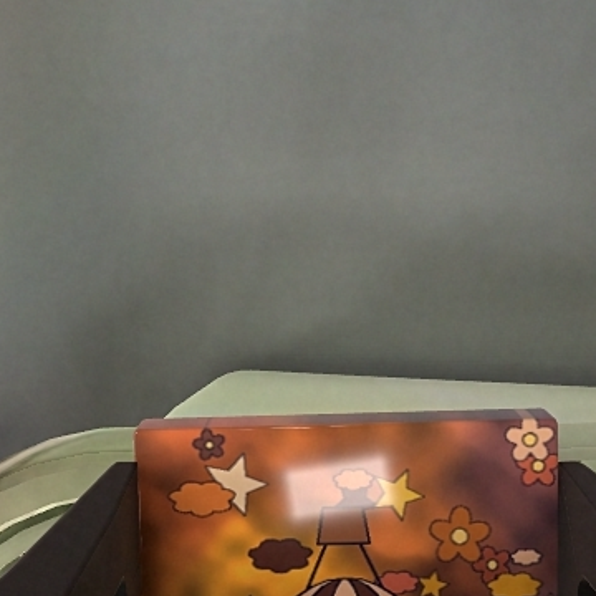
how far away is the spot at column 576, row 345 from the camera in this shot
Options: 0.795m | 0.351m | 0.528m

0.351m

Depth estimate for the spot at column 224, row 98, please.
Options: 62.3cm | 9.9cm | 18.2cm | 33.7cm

33.7cm

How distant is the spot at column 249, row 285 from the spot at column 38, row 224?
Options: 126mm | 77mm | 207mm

77mm

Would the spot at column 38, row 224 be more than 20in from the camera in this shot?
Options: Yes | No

No

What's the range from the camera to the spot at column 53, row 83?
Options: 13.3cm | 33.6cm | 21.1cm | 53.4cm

33.6cm

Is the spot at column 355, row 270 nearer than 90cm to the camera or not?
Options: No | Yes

Yes

